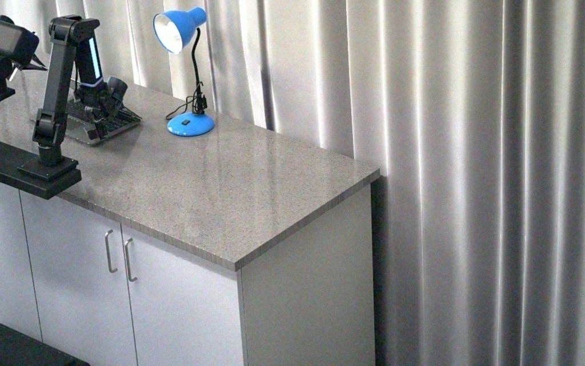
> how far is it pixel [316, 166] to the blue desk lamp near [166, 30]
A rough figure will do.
2 feet
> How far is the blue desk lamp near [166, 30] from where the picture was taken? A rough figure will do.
15 feet
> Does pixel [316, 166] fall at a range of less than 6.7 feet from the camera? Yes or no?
no
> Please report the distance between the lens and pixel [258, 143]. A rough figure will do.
15 feet
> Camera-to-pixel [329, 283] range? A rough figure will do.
14 feet
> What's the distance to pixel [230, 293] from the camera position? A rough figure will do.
13 feet
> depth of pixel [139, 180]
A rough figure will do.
14 feet
